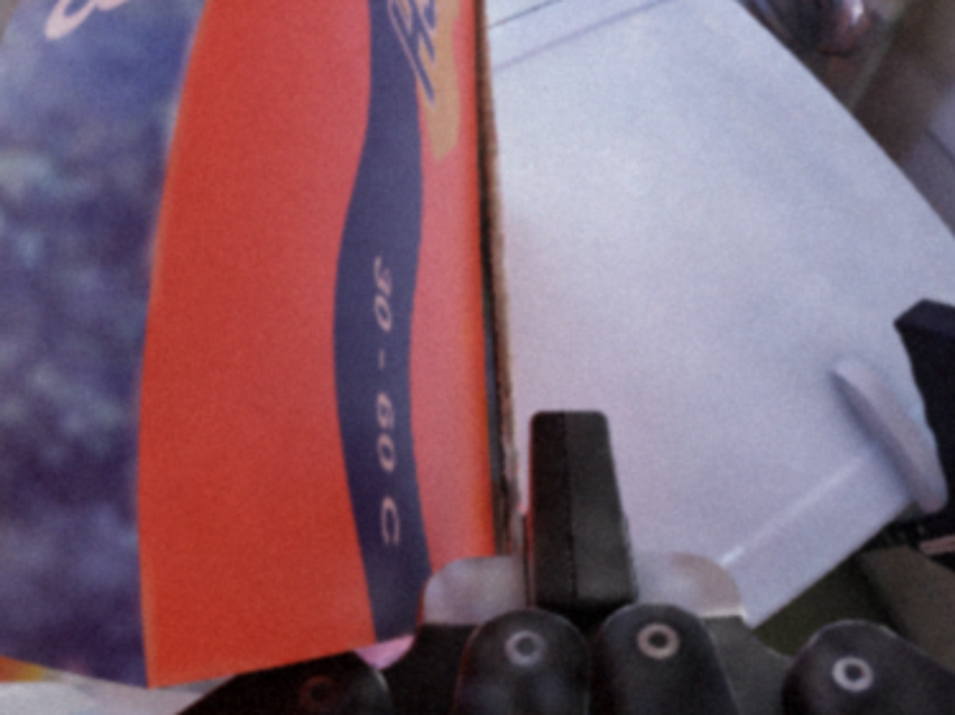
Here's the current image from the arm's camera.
The up/down offset of the point at column 647, row 8 from the tool axis, in the end effector's frame, is 54 mm up.
In the photo, the point at column 751, row 414 is found to the right of the gripper.
The point at column 647, row 8 appears at a camera distance of 453 mm.
The lateral offset of the point at column 647, row 8 from the gripper fingertips is 77 mm to the right.
Only counting the approach direction, the point at column 683, row 254 is forward of the fingertip plane by 280 mm.
Along the gripper's pointing direction, the point at column 751, row 414 lies ahead of the fingertips by 208 mm.
From the hand's current position, the point at column 683, row 254 is to the right.
